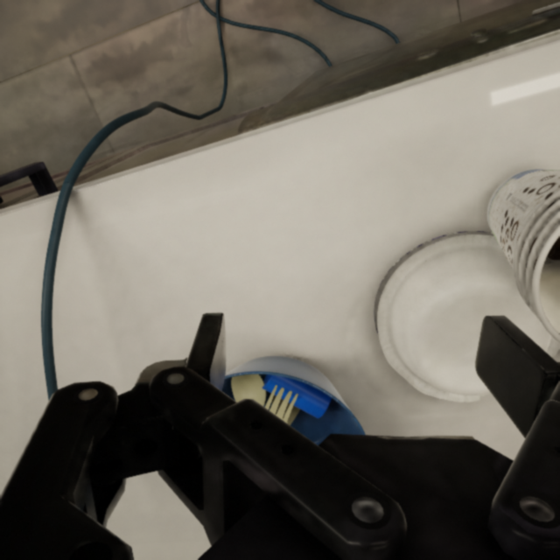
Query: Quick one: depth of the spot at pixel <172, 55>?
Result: The picture puts the spot at pixel <172, 55> at a depth of 117.0 cm.
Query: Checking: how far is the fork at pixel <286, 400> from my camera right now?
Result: The fork at pixel <286, 400> sits 43.8 cm from the camera.
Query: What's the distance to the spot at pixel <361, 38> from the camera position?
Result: From the viewpoint of this photo, the spot at pixel <361, 38> is 108.6 cm away.
